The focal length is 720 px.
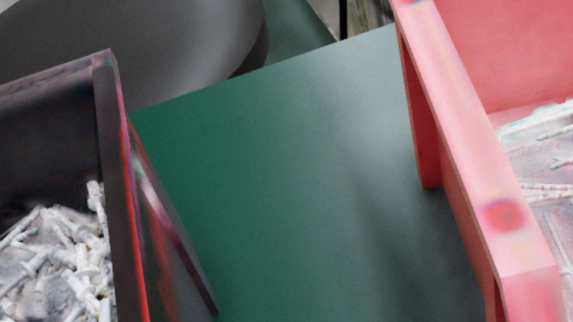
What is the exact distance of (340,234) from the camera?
223mm

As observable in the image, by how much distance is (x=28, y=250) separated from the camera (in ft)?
0.61

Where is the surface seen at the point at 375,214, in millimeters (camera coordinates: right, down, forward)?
(28, 17, 225)

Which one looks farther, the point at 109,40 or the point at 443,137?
the point at 109,40

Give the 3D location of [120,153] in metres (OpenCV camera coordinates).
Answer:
(-0.034, -0.002, 0.151)

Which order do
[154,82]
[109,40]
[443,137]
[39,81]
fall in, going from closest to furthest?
[443,137] < [39,81] < [154,82] < [109,40]

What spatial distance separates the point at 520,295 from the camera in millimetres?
114

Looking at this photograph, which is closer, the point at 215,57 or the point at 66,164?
the point at 66,164

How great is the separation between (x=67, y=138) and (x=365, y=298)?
0.299 ft

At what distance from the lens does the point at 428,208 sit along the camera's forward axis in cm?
22.1

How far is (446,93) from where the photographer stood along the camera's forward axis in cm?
14.8

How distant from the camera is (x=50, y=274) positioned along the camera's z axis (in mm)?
182

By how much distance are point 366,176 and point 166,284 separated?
0.310 feet

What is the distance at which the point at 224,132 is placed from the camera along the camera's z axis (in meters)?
0.27

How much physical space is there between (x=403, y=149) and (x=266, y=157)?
48mm

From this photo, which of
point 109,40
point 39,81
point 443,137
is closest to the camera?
point 443,137

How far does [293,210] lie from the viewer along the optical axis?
23.4cm

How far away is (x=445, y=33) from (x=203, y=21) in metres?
0.58

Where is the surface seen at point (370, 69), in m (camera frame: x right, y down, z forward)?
(0.032, -0.035, 0.276)

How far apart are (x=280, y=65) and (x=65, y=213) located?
0.12m

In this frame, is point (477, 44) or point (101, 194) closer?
point (101, 194)

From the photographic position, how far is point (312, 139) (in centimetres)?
25.6

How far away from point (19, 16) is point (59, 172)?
67.8 cm
